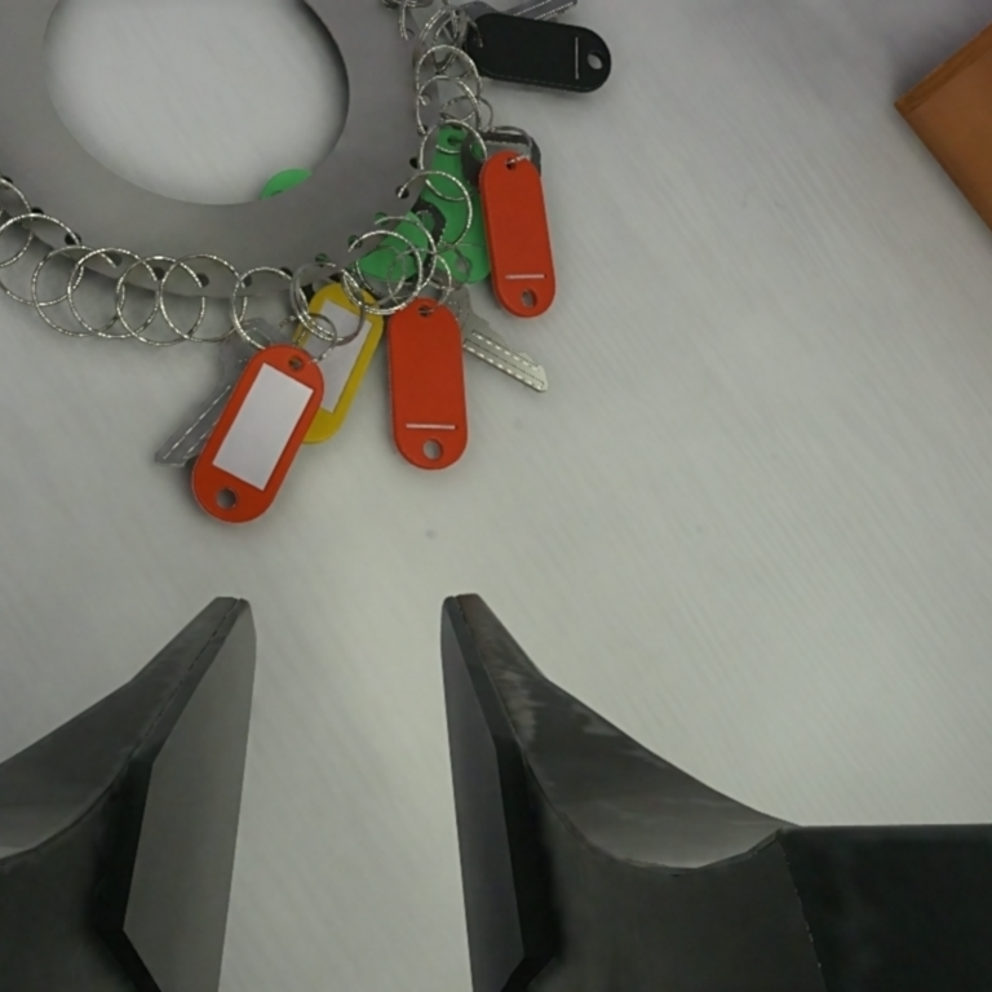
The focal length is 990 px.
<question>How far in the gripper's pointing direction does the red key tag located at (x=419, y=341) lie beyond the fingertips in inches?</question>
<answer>5.1in</answer>
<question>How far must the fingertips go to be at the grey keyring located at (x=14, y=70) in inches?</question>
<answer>7.8in</answer>
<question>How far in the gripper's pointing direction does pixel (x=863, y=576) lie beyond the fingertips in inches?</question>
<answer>3.7in</answer>
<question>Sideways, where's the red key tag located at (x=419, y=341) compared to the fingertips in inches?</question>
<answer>Right 0.7in</answer>
